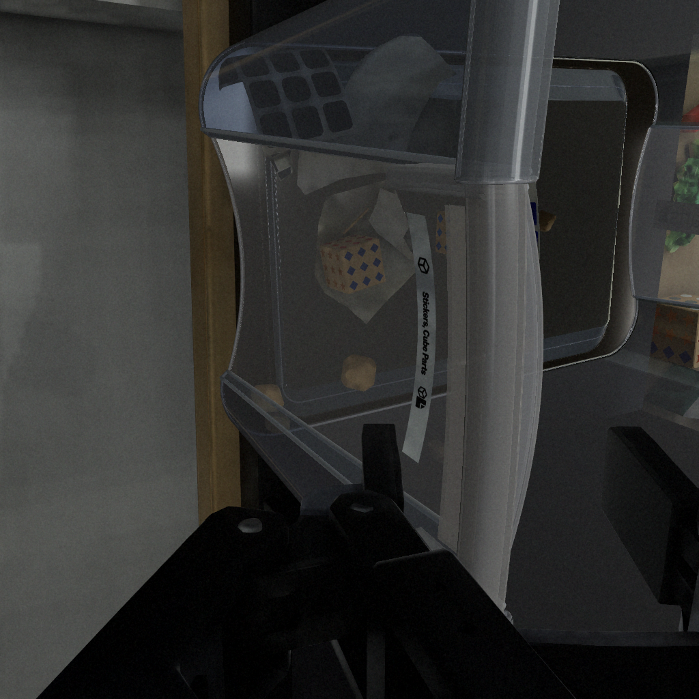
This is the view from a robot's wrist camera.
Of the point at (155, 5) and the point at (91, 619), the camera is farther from the point at (91, 619).
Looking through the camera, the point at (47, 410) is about 596 mm away.
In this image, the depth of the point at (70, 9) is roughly 495 mm.
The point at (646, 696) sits 83 mm from the camera.
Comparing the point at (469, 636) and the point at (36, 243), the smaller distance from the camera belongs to the point at (469, 636).
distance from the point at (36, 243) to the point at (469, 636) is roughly 557 mm
